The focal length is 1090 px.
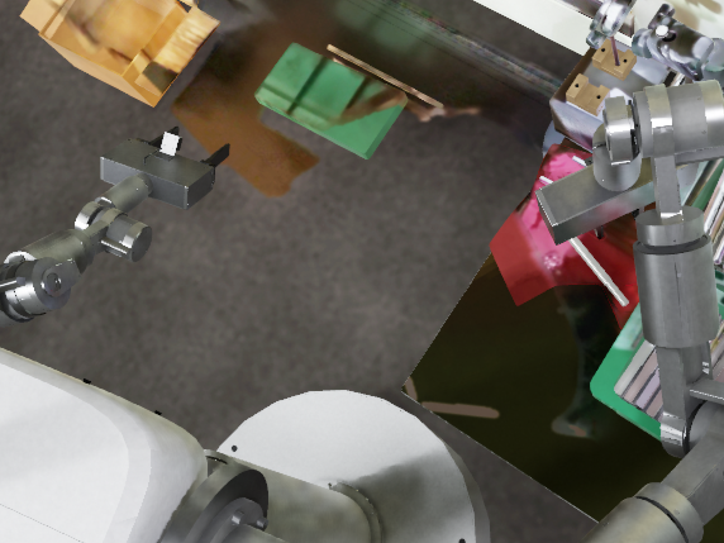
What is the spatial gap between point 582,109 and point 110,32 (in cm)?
151.9

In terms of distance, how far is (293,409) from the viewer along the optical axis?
6.307 feet

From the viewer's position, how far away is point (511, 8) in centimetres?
156.5

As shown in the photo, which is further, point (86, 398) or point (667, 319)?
point (667, 319)

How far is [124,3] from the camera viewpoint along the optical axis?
2.57 metres

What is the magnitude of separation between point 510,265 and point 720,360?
0.31 metres

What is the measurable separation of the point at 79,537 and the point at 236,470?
126 mm

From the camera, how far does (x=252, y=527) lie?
0.84m

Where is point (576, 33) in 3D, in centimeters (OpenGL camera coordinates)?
(29.9, 33.2, -150.7)

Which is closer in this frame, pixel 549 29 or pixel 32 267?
pixel 32 267

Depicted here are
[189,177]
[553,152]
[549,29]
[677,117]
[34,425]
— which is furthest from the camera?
[189,177]

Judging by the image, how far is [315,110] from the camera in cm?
214.6

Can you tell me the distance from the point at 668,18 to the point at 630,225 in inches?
12.80

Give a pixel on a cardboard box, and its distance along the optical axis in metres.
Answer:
[153,49], 2.356 metres

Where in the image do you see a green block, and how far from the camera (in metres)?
[328, 106], 2.142 metres

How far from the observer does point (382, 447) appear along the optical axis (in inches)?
73.51

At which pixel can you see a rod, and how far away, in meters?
(590,260), 1.383 meters

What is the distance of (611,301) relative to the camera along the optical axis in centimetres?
137.7

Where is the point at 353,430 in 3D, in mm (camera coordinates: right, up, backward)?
(-14, -276, -1887)

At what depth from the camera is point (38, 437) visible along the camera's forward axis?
791 millimetres
